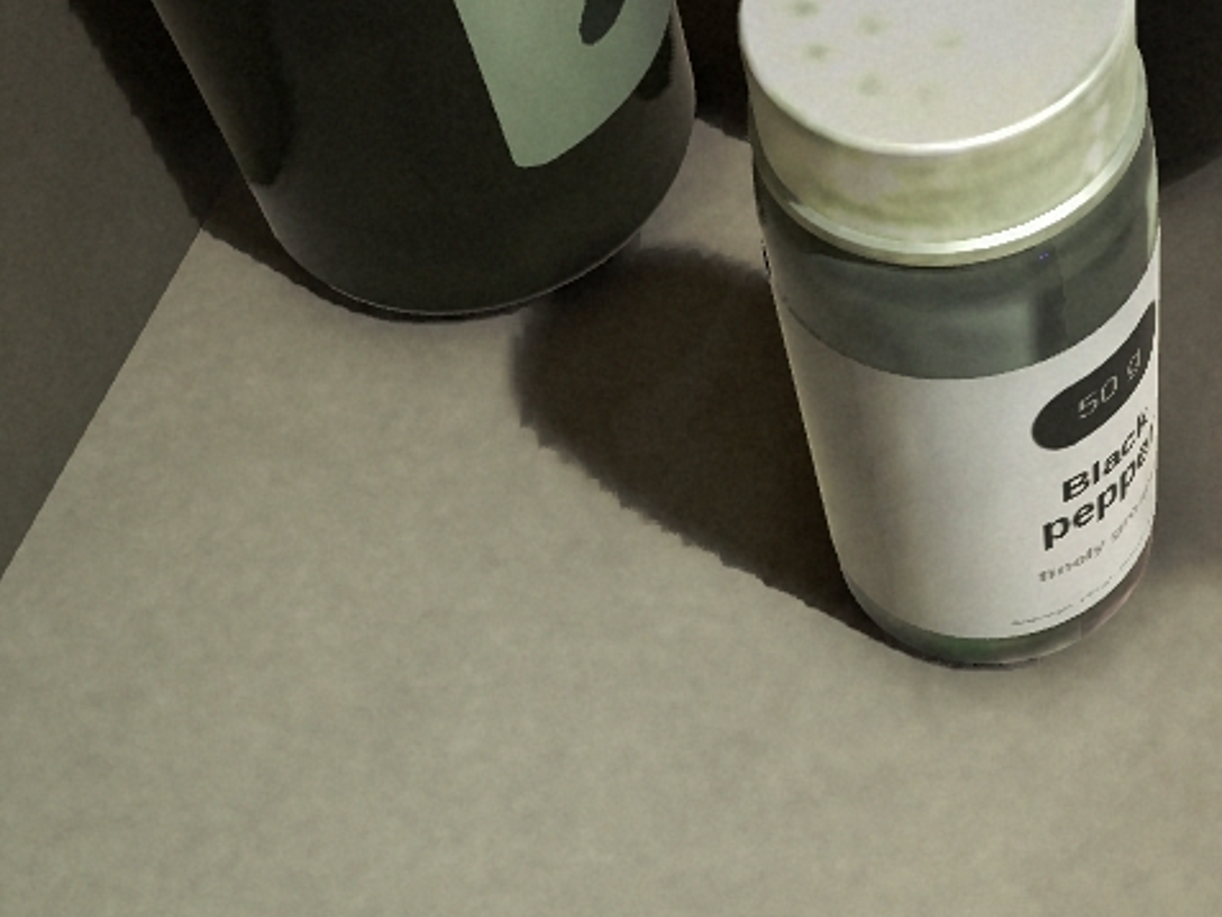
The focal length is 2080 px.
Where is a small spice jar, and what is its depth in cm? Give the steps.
Position in the image: (982, 390)
Edges: (784, 334), (1157, 295)
Size in the image = √((1157 - 784)² + (334 - 295)²) = 375 px
Real size ≈ 4.3 cm
Depth = focal length · real size / size in the image = 2080 · 4.3 / 375 = 23.9 cm
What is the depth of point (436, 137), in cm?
29.4
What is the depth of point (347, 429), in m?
0.33
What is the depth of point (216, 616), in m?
0.31
